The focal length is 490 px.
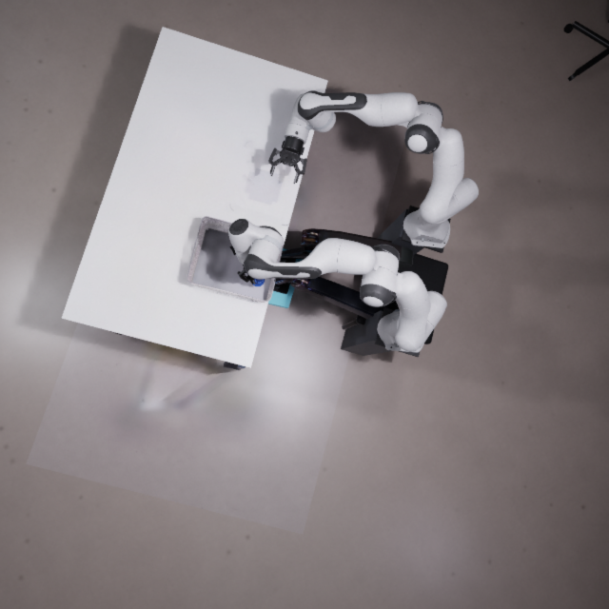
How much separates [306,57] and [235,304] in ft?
6.25

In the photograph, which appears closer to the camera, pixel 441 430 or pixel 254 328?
pixel 254 328

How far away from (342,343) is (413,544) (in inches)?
46.80

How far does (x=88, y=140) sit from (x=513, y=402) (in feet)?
9.66

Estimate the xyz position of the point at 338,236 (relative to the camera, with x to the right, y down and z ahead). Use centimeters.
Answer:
(16.3, -32.9, 234.4)

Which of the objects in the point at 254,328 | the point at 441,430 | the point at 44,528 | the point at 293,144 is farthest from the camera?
the point at 441,430

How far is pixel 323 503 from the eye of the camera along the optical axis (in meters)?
2.69

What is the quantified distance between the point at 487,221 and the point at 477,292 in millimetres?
472

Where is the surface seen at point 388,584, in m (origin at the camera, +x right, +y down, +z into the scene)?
(0.463, 1.542, 2.670)

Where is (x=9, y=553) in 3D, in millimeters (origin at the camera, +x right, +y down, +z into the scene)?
(-1484, 1250, 2437)

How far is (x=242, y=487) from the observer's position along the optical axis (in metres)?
2.64

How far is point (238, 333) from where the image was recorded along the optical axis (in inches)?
78.96

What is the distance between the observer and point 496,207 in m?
3.10

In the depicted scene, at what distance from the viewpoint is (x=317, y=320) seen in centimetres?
283.2

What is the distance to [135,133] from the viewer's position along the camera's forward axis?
2069 millimetres

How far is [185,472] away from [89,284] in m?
1.21

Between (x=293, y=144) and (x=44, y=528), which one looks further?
(x=44, y=528)

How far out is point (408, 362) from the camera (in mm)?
2872

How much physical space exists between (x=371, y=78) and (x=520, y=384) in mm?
2138

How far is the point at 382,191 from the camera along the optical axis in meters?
3.01

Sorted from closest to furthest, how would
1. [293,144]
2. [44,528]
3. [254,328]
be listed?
[293,144], [254,328], [44,528]

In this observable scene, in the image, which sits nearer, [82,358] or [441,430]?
[82,358]

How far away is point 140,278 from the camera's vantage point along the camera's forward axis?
6.506 ft
